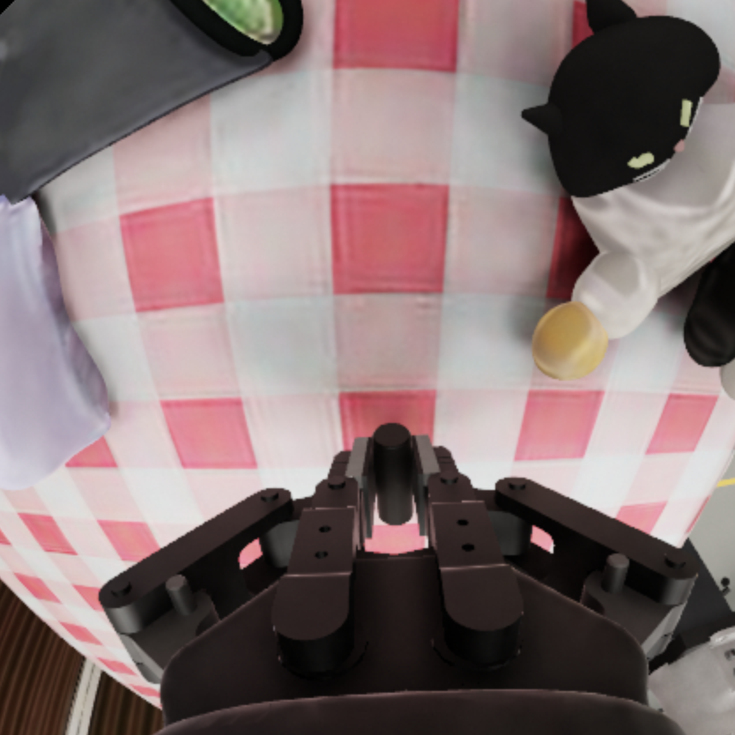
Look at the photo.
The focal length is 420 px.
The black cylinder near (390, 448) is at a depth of 5.4 inches.
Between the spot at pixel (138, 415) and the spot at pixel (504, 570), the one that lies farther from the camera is the spot at pixel (138, 415).
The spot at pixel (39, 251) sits 5.0 inches from the camera.
